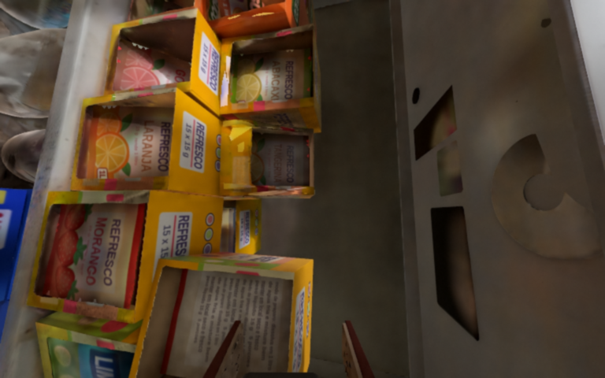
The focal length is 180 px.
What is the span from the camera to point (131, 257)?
0.446ft

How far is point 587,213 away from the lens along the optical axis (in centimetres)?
10.3

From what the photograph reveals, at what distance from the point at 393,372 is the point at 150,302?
0.440m

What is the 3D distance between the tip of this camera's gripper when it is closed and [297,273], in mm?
40

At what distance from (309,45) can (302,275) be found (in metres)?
0.262

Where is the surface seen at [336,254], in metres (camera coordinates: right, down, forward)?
(0.075, 0.144, 0.390)

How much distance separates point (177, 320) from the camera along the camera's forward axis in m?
0.151

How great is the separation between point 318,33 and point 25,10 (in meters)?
0.659

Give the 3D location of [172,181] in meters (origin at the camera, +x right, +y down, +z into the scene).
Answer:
(-0.113, -0.007, 0.156)

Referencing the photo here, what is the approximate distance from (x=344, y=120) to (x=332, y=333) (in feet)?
1.541

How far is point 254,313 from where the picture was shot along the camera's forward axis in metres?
0.146

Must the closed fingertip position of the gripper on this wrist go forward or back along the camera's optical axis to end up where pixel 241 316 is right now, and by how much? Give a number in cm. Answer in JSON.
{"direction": "forward", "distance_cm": 2.9}

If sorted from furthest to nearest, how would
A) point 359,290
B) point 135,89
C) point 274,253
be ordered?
point 274,253 > point 359,290 > point 135,89

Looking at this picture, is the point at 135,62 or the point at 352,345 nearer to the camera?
the point at 352,345

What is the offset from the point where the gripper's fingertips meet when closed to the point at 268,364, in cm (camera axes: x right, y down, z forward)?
(-2.0, 3.5, 1.9)

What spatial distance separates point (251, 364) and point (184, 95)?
0.237m

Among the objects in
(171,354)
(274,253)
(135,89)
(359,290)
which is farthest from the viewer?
(274,253)

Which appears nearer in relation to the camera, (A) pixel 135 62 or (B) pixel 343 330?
(B) pixel 343 330

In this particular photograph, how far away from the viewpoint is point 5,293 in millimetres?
287

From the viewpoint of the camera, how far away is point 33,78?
11.87 inches

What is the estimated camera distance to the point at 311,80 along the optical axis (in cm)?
23.0

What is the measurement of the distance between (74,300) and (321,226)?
13.66 inches

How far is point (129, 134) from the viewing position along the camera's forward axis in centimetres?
18.3

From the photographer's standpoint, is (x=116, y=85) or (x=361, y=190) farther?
(x=361, y=190)

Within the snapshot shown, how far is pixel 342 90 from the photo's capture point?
1.447 feet

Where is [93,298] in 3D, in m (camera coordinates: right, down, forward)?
(-0.165, 0.087, 0.141)

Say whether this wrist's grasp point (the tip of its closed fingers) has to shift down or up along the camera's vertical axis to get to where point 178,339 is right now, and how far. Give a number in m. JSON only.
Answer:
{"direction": "down", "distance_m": 0.026}
